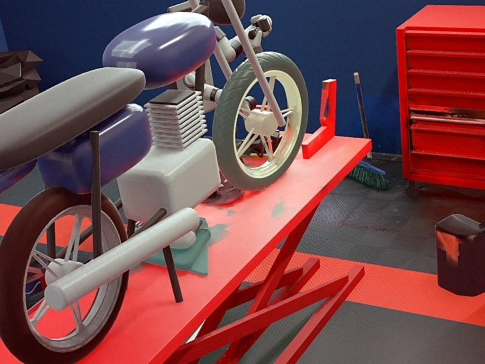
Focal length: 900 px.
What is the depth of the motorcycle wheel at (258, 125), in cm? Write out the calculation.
Physical span: about 58.1 cm
Edges: (242, 190), (277, 52)
Span in the image = sqrt((277 - 242)^2 + (190 - 52)^2) = 142 px
Distance from the camera = focal length * physical span / span in the image = 900 * 58.1 / 142 = 368.2 cm
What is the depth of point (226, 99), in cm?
352.5
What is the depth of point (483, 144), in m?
4.630
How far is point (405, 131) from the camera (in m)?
4.816
